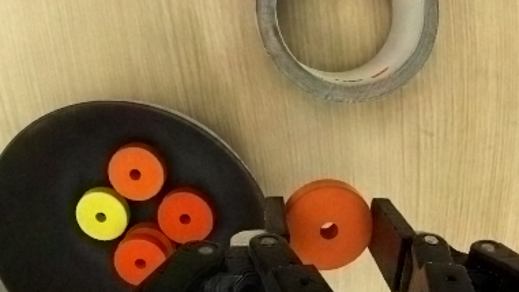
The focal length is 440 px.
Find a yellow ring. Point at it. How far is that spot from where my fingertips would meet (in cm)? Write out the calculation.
Where the fingertips would meet: pixel (325, 219), depth ≈ 17.4 cm
Yellow ring: pixel (111, 231), depth ≈ 28.4 cm
Forward = object depth - fingertip depth = 28.4 - 17.4 = 11.0 cm
Right of the fingertips ≈ -11.8 cm
Down from the fingertips ≈ 1.2 cm
Total distance = sqrt(forward^2 + right^2 + down^2) = sqrt(11.0^2 + (-11.8)^2 + 1.2^2) = 16.2 cm
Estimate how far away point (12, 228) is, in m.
0.255
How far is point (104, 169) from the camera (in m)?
0.278
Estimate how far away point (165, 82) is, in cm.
25.6
